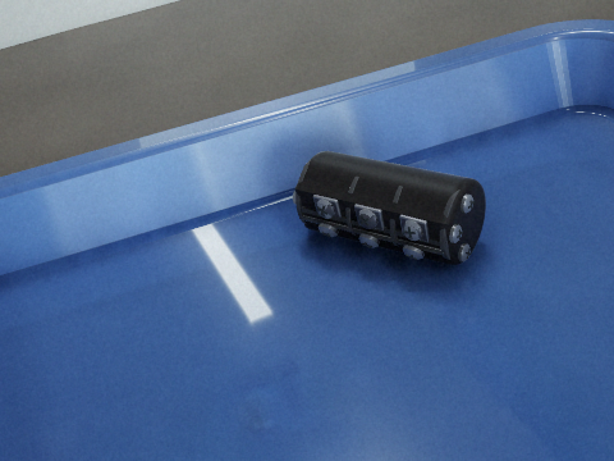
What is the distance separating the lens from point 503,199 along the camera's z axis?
0.983ft

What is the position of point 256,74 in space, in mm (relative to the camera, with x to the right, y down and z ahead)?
(-28, -85, 444)

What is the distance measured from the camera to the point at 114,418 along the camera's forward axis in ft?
0.778

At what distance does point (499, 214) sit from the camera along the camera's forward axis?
292 mm

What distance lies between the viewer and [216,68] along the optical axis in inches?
18.13

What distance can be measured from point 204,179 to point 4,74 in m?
0.254

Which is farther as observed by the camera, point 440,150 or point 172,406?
point 440,150

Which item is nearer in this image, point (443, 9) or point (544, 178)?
point (544, 178)

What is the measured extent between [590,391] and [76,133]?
291mm

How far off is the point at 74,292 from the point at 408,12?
28.8 centimetres

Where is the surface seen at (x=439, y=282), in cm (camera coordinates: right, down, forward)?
(4.3, 1.7, 26.6)

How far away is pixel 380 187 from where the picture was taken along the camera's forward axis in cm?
26.8

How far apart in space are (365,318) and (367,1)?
0.312m

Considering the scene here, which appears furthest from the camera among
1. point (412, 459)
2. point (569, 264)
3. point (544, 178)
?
point (544, 178)

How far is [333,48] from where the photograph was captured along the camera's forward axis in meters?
0.459

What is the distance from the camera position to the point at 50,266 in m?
0.307

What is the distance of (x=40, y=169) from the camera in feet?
1.015

